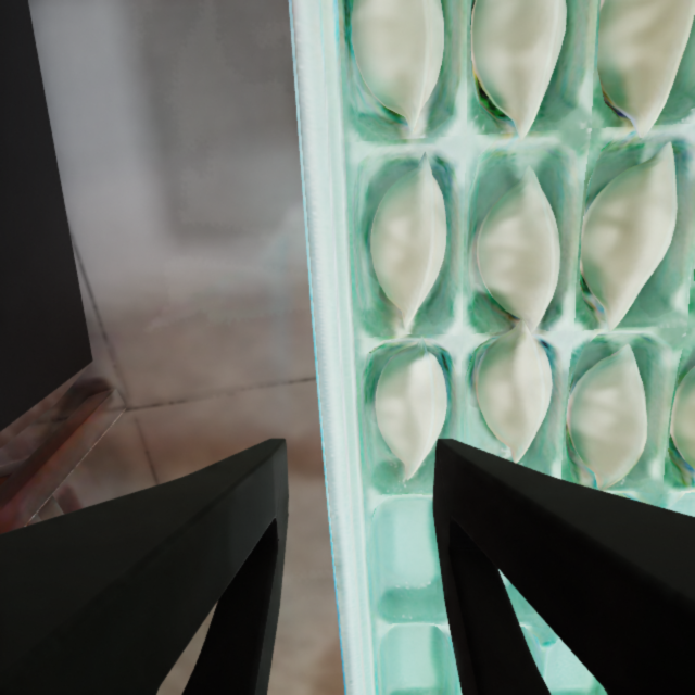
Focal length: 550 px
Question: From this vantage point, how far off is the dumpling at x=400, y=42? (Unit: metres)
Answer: 0.151 m.

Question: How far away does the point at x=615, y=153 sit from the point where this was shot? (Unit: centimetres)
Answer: Estimated at 17.5 cm.

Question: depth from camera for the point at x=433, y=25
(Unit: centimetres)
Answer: Its depth is about 14.9 cm.

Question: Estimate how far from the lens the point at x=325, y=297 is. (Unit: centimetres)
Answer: About 16.6 cm.

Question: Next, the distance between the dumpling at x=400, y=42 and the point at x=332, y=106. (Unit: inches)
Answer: Estimated: 1.0 in.

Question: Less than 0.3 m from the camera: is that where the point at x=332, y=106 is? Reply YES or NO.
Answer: YES.

